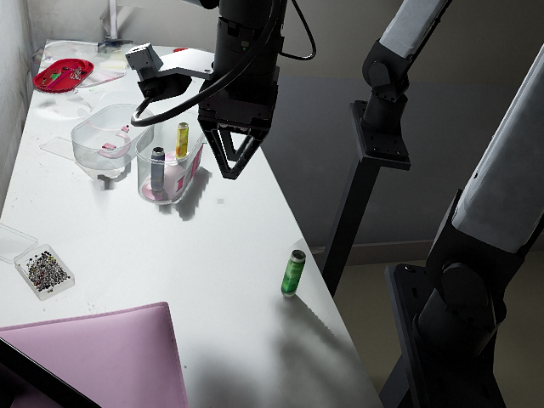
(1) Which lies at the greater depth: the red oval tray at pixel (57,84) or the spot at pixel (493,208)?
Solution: red oval tray at pixel (57,84)
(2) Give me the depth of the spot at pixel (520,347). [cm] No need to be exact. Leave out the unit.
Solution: 158
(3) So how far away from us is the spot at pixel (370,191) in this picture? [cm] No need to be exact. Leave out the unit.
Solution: 90
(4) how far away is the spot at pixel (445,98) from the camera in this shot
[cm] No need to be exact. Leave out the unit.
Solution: 141
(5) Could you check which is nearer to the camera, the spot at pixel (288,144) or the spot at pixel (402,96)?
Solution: spot at pixel (402,96)
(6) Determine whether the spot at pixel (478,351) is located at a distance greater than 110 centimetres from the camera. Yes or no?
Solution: No.
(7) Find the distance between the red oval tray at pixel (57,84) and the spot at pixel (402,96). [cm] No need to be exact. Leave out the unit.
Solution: 60
